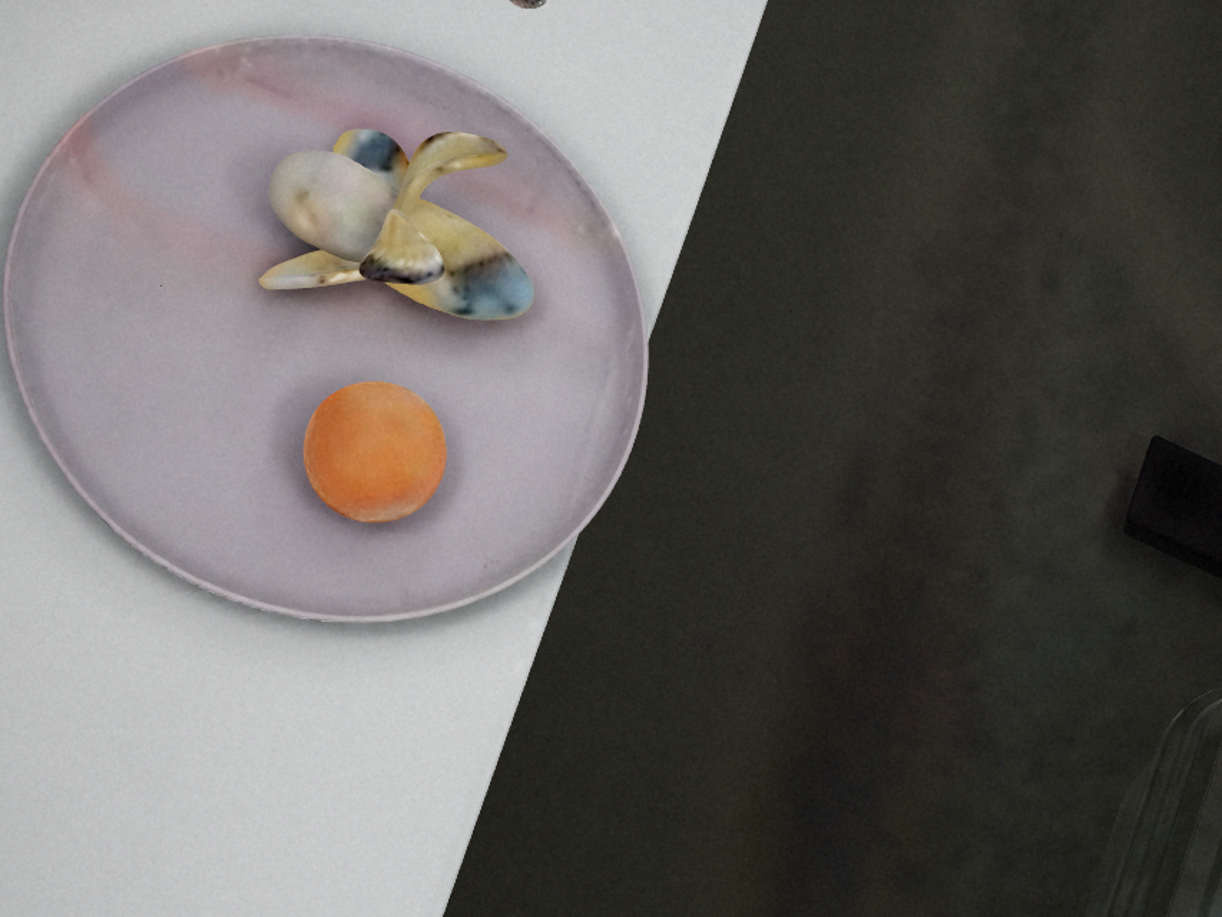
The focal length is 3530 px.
**Question:** Tell me if the small orange ball near (366, 440) would slide into a 0.096 m opening without touching the sides.
A) Yes
B) No
**Answer:** A

**Question:** Need depth of the banana near (451, 258) from the camera.
A) 2.32 m
B) 1.47 m
**Answer:** B

**Question:** Work out how far the small orange ball near (366, 440) is from the camera's viewpoint.
A) 1.42 m
B) 0.80 m
**Answer:** A

